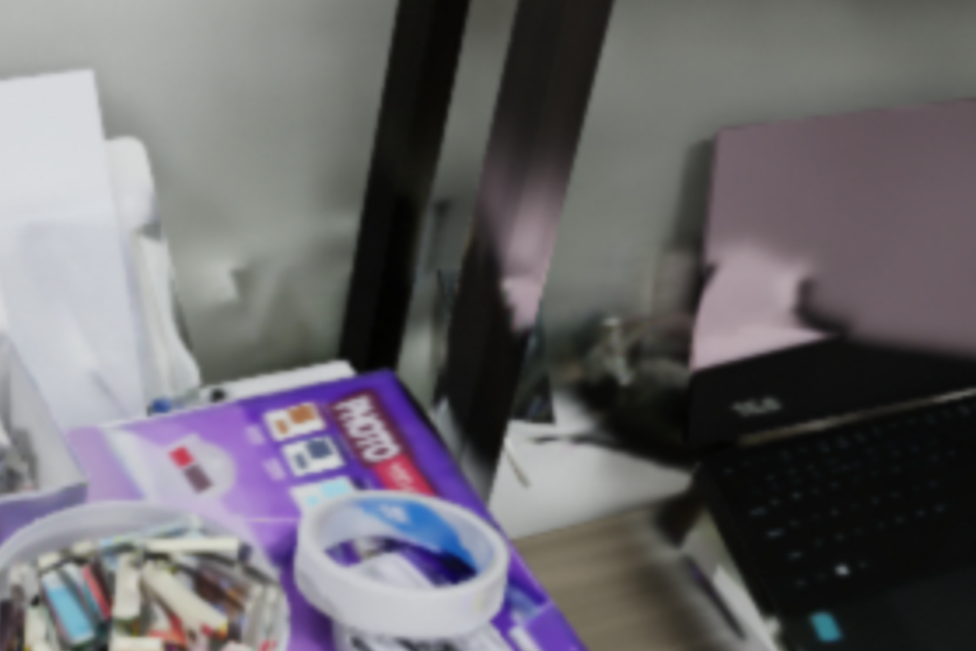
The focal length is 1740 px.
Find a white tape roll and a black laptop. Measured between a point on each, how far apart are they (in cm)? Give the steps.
White tape roll: pixel (467, 540), depth ≈ 75.2 cm
Black laptop: pixel (841, 309), depth ≈ 124.4 cm
Offset across the image ≈ 32.8 cm
Depth offset = 124.4 − 75.2 = 49.2 cm
Total distance = √(offset across the image² + depth offset²) = √(32.8² + 49.2²) = 59.1 cm
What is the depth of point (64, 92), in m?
0.913
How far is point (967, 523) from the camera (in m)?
1.233
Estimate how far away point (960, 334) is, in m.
1.304
